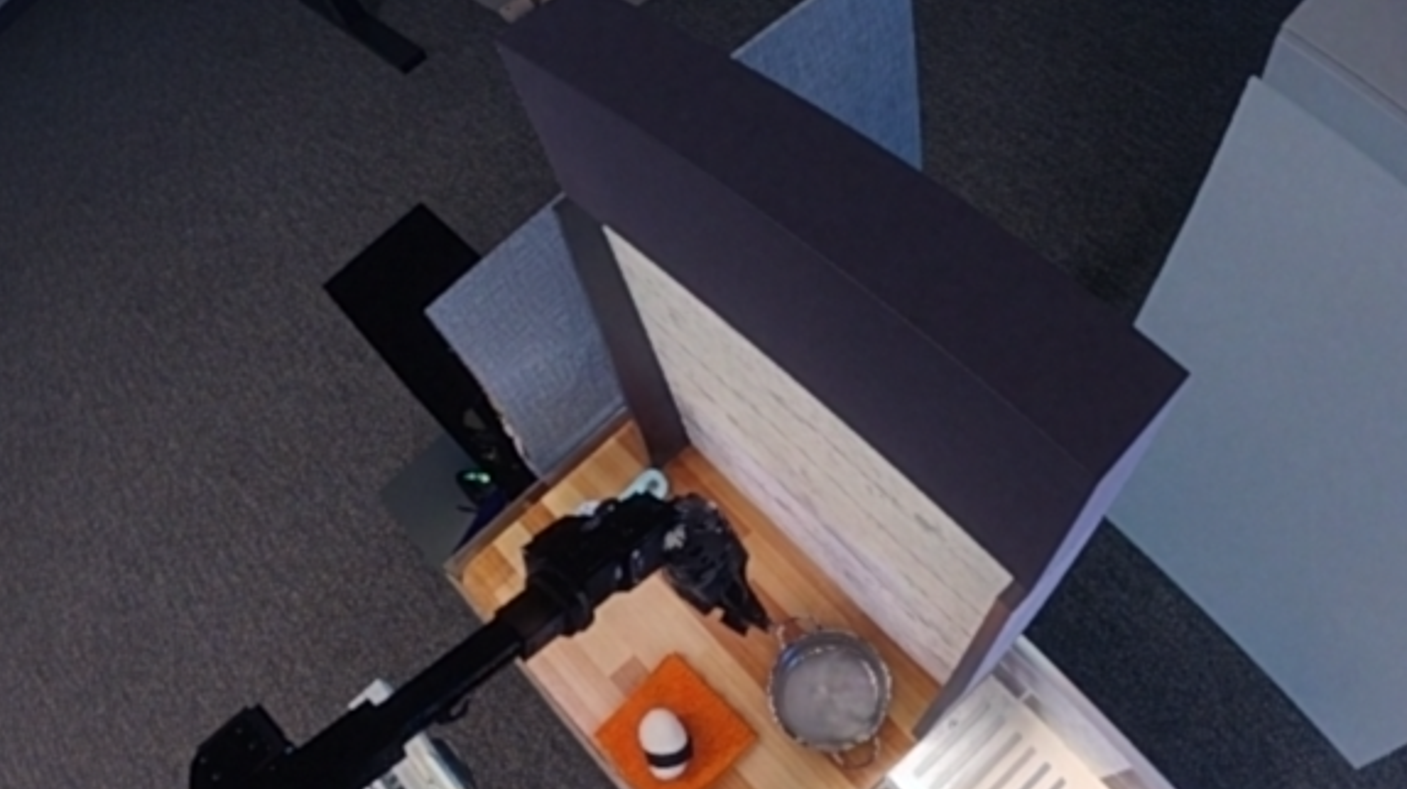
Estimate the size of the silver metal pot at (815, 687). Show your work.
Real span ≈ 9.7 cm
Opposite edges: (816, 749), (841, 629)
Span in pixels = √((841 - 816)² + (749 - 629)²) = 123 px
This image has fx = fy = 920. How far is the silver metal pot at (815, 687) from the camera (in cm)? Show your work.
Distance from the camera = focal length · real span / span in pixels = 920 · 9.7 / 123 = 72.6 cm
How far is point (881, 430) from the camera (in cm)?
38.9
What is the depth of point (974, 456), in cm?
32.7
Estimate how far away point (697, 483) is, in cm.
81.5
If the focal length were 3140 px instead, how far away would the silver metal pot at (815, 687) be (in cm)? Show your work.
Distance from the camera = focal length · real span / span in pixels = 3140 · 9.7 / 123 = 247.6 cm
